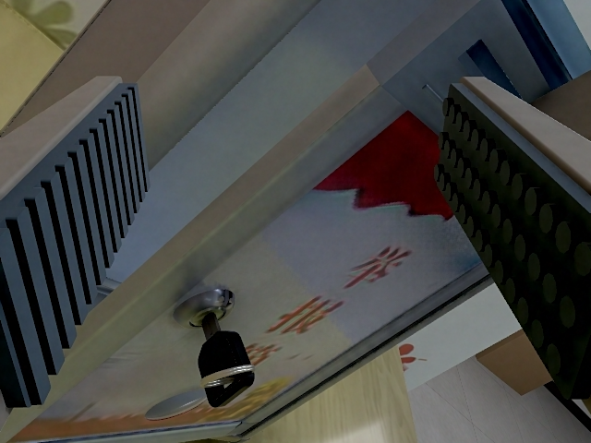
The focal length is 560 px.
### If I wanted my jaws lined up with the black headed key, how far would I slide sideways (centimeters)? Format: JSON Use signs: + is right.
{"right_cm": -2.1}

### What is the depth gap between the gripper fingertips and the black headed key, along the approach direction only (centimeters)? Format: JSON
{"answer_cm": 3.8}

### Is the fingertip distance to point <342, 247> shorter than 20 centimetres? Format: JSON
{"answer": true}

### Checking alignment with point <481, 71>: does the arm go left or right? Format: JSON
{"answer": "right"}

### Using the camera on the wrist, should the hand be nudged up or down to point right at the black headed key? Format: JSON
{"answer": "down"}

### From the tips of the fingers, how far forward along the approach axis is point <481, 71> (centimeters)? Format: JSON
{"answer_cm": 5.6}

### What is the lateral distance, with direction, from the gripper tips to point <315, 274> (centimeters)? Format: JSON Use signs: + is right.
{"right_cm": 1.0}

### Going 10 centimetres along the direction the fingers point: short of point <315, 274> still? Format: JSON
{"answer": false}

